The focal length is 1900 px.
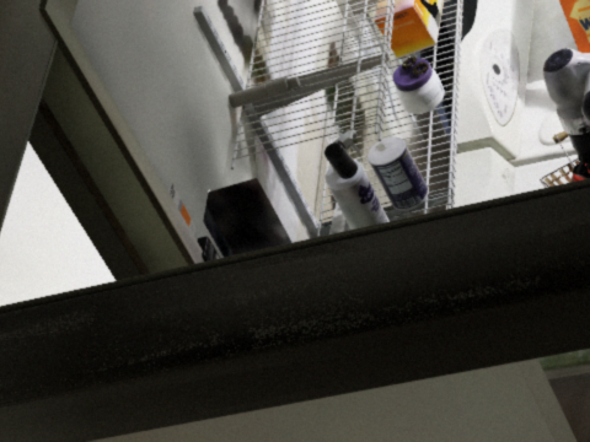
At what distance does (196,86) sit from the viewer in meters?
3.662

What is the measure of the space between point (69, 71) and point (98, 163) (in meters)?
0.200

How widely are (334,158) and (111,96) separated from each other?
560 millimetres

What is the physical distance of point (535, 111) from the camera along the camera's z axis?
4.591m

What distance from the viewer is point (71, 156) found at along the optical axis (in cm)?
324.1

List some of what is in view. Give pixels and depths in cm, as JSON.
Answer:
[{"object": "white jar", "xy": [422, 101], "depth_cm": 420.4}, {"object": "slatted basket", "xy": [564, 136], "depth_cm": 426.1}]

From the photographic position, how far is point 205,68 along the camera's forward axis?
373.8 cm

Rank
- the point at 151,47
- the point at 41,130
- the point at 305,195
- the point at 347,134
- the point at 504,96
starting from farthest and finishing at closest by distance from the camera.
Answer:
the point at 504,96 > the point at 305,195 > the point at 347,134 > the point at 151,47 > the point at 41,130

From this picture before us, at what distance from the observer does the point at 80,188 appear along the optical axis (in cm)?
328.6

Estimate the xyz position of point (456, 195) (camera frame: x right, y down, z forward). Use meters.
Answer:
(0.371, -0.058, 4.352)

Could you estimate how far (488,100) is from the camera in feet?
14.810

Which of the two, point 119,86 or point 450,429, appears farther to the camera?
point 119,86

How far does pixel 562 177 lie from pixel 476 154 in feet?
0.685

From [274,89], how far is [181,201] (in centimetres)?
43.8

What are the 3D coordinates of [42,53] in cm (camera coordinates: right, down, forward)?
(-40.4, -26.8, 303.3)

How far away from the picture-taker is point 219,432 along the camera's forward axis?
93.08 inches

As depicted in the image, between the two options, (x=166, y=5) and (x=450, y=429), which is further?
(x=166, y=5)

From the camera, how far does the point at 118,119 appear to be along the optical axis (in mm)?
3230
